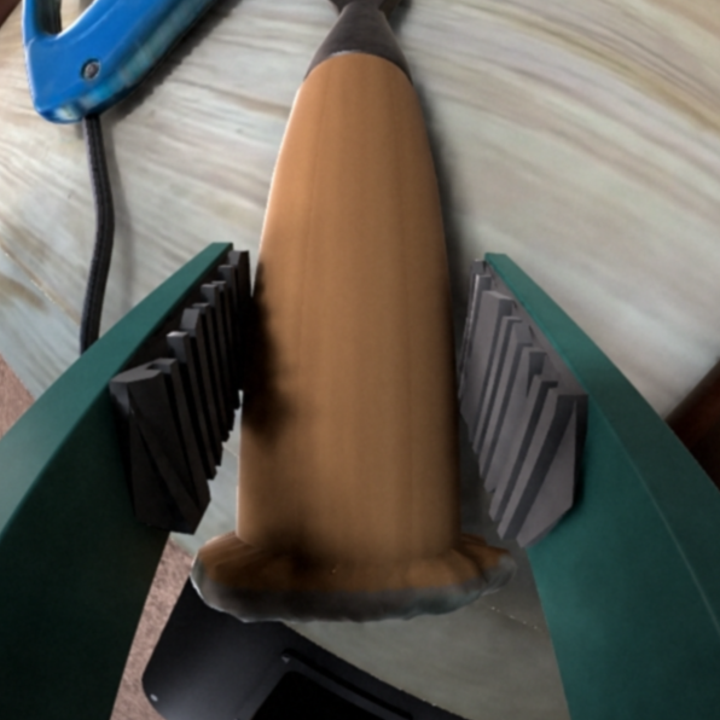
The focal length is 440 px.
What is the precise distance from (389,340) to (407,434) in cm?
1.4

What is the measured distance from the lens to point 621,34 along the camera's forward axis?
91mm

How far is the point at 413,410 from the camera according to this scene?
6.2cm

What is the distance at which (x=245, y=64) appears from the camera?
0.393 feet

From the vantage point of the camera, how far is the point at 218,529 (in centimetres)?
12.0

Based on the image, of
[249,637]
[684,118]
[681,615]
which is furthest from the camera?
[249,637]

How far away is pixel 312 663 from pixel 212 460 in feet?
1.630

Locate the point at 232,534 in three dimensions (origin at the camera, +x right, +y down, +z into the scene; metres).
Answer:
(-0.022, 0.030, 0.069)

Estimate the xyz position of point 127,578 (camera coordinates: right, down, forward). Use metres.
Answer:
(-0.024, 0.023, 0.038)

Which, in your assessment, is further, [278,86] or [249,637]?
[249,637]

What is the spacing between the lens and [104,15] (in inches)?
4.11

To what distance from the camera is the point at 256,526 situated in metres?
0.061

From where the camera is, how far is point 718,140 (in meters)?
0.084

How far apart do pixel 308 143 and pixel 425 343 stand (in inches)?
1.67

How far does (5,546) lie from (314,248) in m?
0.057

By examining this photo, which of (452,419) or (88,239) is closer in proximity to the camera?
(452,419)

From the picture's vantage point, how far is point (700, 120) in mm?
85
